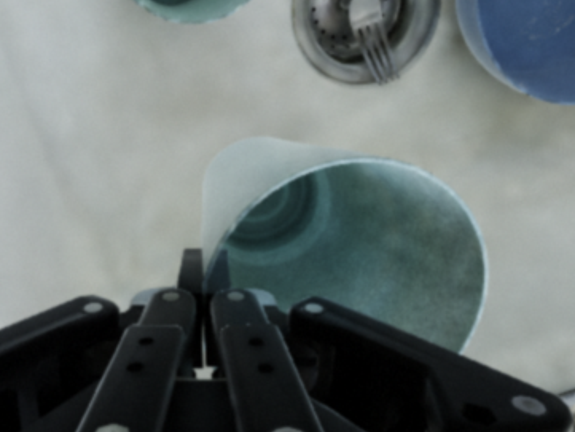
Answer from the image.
How far away from the viewer does the spot at (145, 330) sit? Tell me briefly.
Answer: Approximately 10.5 cm.
Straight-line distance, the spot at (285, 47) to the spot at (102, 292)? Tell me briefly.
Answer: 23.1 cm
How much farther off is the spot at (285, 47) than the spot at (37, 423)? Tell me briefly.
Answer: I'd say 32.9 cm.
what depth is the spot at (102, 292) at
Tell me briefly.
Answer: About 38.3 cm.
What distance separates the spot at (252, 50) from the spot at (37, 423)? Tell me briefly.
Answer: It's about 36.0 cm.
what depth is the spot at (230, 412) at
Tell me briefly.
Answer: It's 9.4 cm away.
